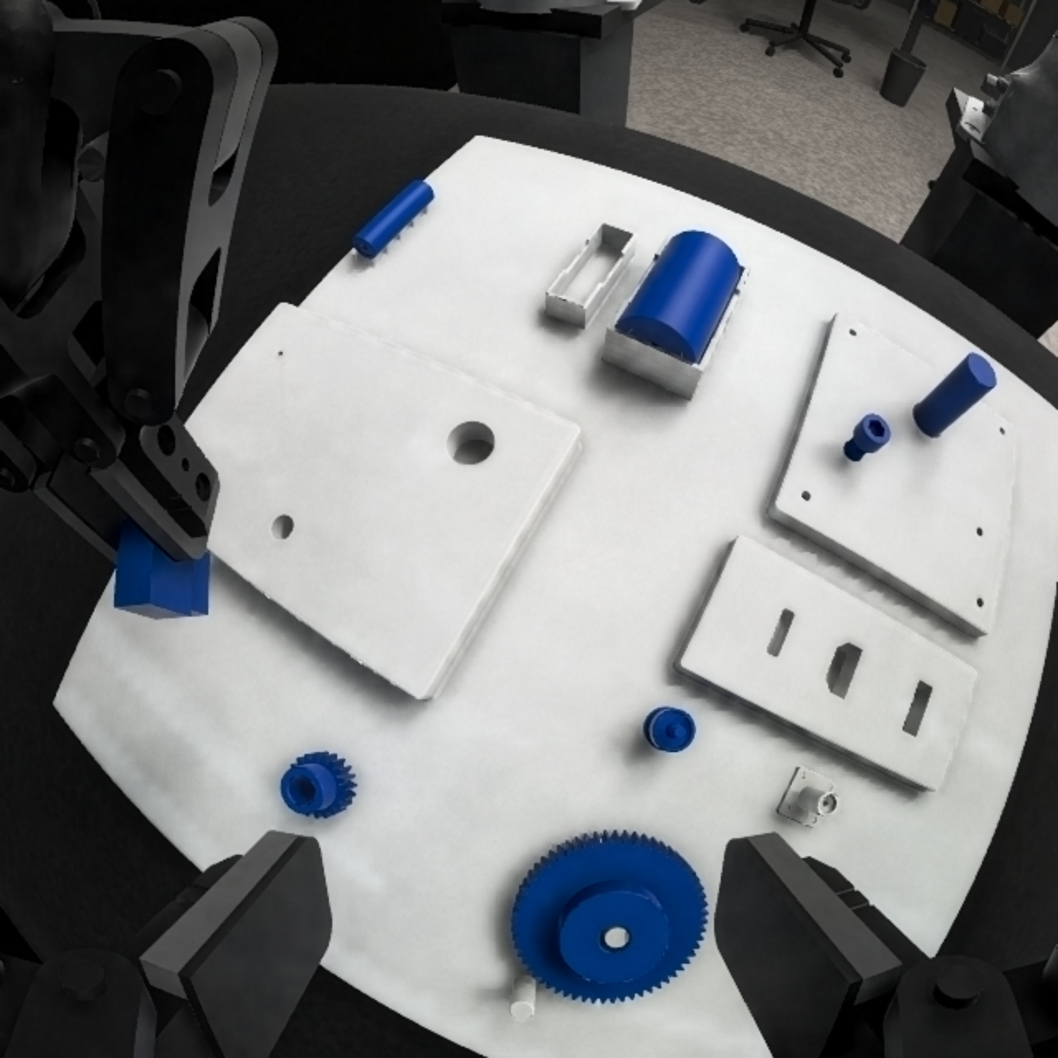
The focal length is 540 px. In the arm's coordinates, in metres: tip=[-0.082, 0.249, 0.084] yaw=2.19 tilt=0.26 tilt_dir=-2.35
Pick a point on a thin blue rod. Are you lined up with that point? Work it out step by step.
Thin blue rod: at (386, 227)
Spot straight below the gripper: (539, 796)
Error right in the image ≈ -0.072 m
Error up in the image ≈ 0.239 m
Image right, in the arm's axes = (cos(yaw), sin(yaw)) = (cos(2.19), sin(2.19)) = (-0.580, 0.814)
Image up, in the arm's axes = (-sin(yaw), cos(yaw)) = (-0.814, -0.580)
Move = error right × image right + error up × image up = -0.072 × (-0.580, 0.814) + 0.239 × (-0.814, -0.580) = (-0.153, -0.197) m
Target = tip + move = (-0.082, 0.249) + (-0.153, -0.197) = (-0.235, 0.052) m
Distance to move = √((-0.153)² + (-0.197)²) = 0.249 m
Lined up (within 0.02 m)? 0.249 ≥ 0.02, so no
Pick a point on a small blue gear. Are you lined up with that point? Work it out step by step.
Small blue gear: at (318, 774)
Spot straight below the gripper: (539, 796)
Error right in the image ≈ -0.067 m
Error up in the image ≈ 0.006 m
Image right, in the arm's axes = (cos(yaw), sin(yaw)) = (cos(2.19), sin(2.19)) = (-0.580, 0.814)
Image up, in the arm's axes = (-sin(yaw), cos(yaw)) = (-0.814, -0.580)
Move = error right × image right + error up × image up = -0.067 × (-0.580, 0.814) + 0.006 × (-0.814, -0.580) = (0.034, -0.058) m
Target = tip + move = (-0.082, 0.249) + (0.034, -0.058) = (-0.048, 0.191) m
Distance to move = √(0.034² + (-0.058)²) = 0.067 m
Lined up (within 0.02 m)? 0.067 ≥ 0.02, so no
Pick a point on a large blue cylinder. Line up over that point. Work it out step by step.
Large blue cylinder: at (660, 313)
Spot straight below the gripper: (539, 796)
Error right in the image ≈ 0.045 m
Error up in the image ≈ 0.157 m
Image right, in the arm's axes = (cos(yaw), sin(yaw)) = (cos(2.19), sin(2.19)) = (-0.580, 0.814)
Image up, in the arm's axes = (-sin(yaw), cos(yaw)) = (-0.814, -0.580)
Move = error right × image right + error up × image up = 0.045 × (-0.580, 0.814) + 0.157 × (-0.814, -0.580) = (-0.154, -0.054) m
Target = tip + move = (-0.082, 0.249) + (-0.154, -0.054) = (-0.236, 0.195) m
Distance to move = √((-0.154)² + (-0.054)²) = 0.163 m
Lined up before the move (within 0.02 m)? 0.163 ≥ 0.02, so no
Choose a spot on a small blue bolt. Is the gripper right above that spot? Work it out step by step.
Small blue bolt: at (865, 442)
Spot straight below the gripper: (539, 796)
Error right in the image ≈ 0.119 m
Error up in the image ≈ 0.113 m
Image right, in the arm's axes = (cos(yaw), sin(yaw)) = (cos(2.19), sin(2.19)) = (-0.580, 0.814)
Image up, in the arm's axes = (-sin(yaw), cos(yaw)) = (-0.814, -0.580)
Move = error right × image right + error up × image up = 0.119 × (-0.580, 0.814) + 0.113 × (-0.814, -0.580) = (-0.161, 0.031) m
Target = tip + move = (-0.082, 0.249) + (-0.161, 0.031) = (-0.243, 0.280) m
Distance to move = √((-0.161)² + 0.031²) = 0.164 m
Lined up (within 0.02 m)? 0.164 ≥ 0.02, so no
